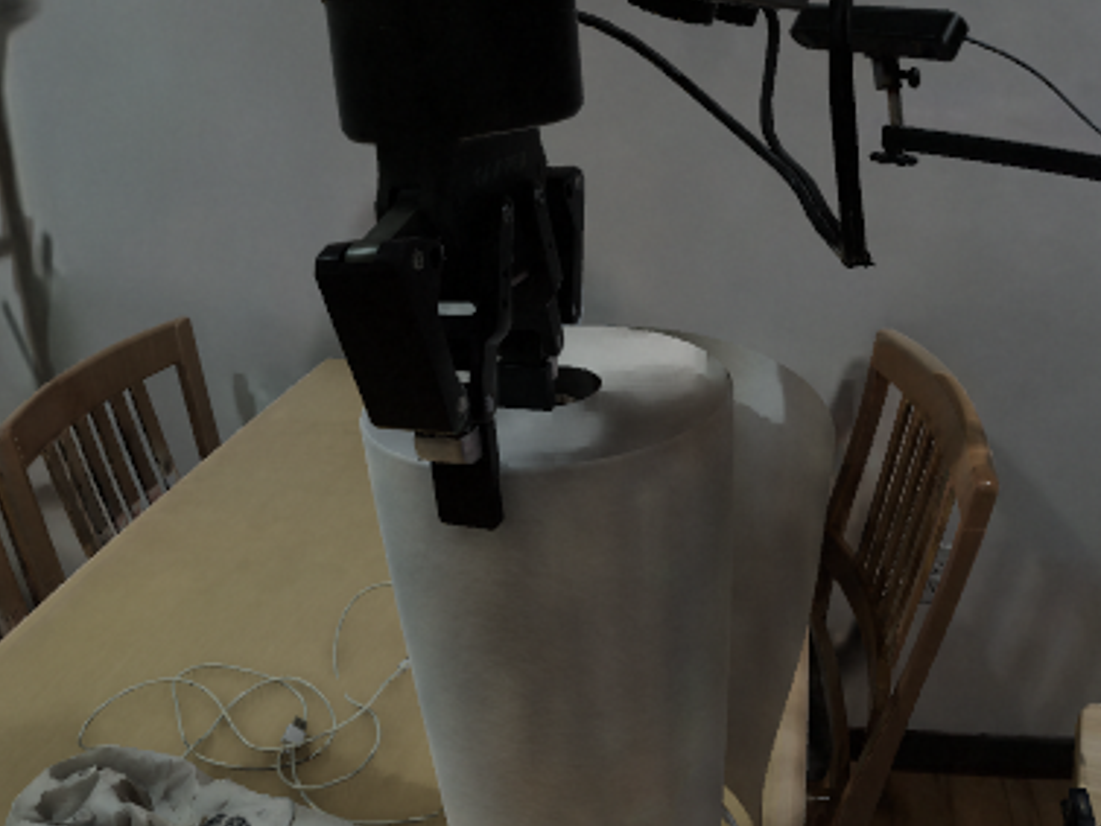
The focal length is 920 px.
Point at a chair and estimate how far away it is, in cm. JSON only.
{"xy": [33, 424], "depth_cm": 109.9}
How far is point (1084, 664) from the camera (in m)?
1.431
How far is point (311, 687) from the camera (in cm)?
73.7
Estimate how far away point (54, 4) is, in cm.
127.6
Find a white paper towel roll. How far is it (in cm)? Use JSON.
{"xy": [588, 696], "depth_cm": 33.4}
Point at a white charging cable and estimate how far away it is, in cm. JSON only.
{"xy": [290, 739], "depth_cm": 67.2}
